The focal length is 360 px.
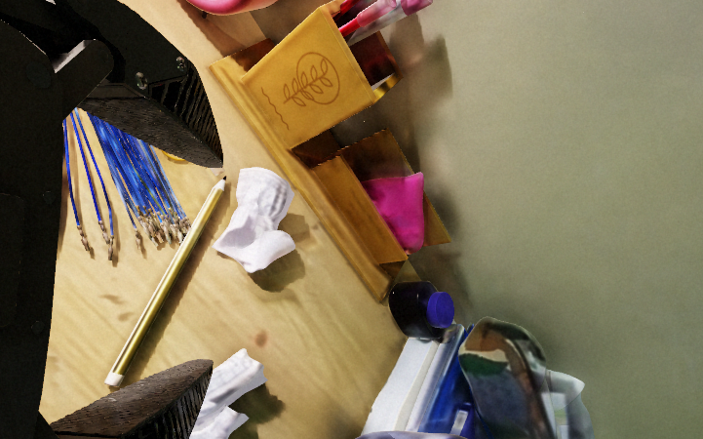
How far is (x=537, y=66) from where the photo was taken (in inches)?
10.25

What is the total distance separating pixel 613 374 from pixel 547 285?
0.489 feet

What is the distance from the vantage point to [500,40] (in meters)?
0.263

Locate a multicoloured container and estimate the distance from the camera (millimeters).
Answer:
(517, 393), 349 millimeters

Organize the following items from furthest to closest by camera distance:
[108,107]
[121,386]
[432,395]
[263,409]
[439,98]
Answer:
[432,395], [439,98], [263,409], [121,386], [108,107]

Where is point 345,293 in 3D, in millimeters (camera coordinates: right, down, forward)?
(-5, 77, 373)

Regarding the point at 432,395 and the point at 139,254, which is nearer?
the point at 139,254

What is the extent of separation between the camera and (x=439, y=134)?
331mm

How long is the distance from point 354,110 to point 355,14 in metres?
0.066

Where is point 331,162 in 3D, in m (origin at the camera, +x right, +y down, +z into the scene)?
(-0.017, -0.053, 0.344)

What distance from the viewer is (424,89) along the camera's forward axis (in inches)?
12.33

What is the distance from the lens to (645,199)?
10.81 inches

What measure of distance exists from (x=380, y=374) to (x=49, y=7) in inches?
15.03

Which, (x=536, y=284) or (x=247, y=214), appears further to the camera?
(x=536, y=284)

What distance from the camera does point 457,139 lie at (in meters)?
0.325

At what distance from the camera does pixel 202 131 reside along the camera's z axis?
0.152 m

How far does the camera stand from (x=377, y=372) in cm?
38.4

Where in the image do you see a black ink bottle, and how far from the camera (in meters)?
[412,295], 0.391 meters

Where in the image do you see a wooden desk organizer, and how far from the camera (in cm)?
(328, 82), 28.2 cm

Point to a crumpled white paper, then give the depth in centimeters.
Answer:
(257, 239), 30.3 centimeters

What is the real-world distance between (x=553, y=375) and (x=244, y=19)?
1.573 feet
